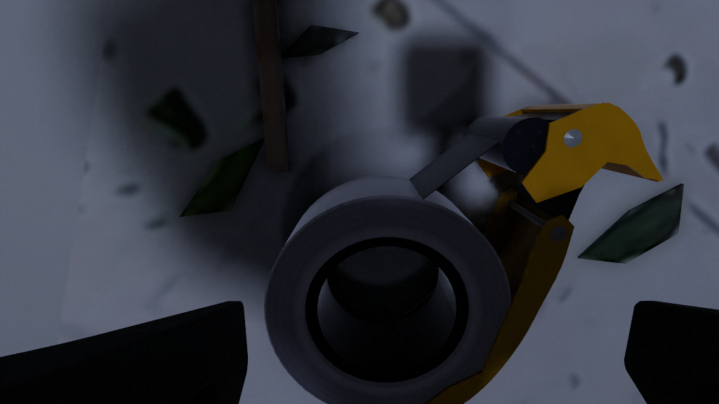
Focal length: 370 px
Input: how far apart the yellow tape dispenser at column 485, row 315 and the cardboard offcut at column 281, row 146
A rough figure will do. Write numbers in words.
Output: Thirteen centimetres
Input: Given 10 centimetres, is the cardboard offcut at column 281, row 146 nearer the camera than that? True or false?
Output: False
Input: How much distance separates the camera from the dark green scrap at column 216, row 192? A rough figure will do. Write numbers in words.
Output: Twenty centimetres
